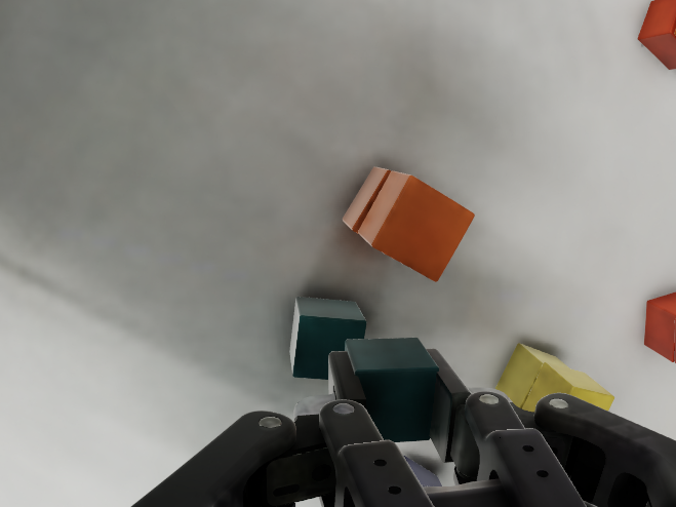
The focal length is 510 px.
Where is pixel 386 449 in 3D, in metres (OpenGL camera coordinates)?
(0.010, -0.038, -0.096)

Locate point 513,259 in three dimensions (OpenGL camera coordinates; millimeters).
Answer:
(79, -2, -224)

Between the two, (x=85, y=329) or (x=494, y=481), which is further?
(x=85, y=329)

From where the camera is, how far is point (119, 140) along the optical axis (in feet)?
0.623

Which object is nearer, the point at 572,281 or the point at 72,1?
the point at 72,1

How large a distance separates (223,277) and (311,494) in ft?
0.368

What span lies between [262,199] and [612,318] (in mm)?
184

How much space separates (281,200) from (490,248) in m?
0.093

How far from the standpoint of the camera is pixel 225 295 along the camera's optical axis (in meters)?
0.209

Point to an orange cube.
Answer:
(402, 209)

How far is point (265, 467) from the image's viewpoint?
10.9cm

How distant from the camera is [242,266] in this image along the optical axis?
0.208 m

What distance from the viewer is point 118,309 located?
204mm

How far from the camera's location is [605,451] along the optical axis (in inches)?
4.18

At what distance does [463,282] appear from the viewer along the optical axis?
22.2cm

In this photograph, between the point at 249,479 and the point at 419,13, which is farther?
the point at 419,13

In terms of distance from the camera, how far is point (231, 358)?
215 millimetres

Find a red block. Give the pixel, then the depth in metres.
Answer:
[663,323], 0.226 metres

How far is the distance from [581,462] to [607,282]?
0.139 metres
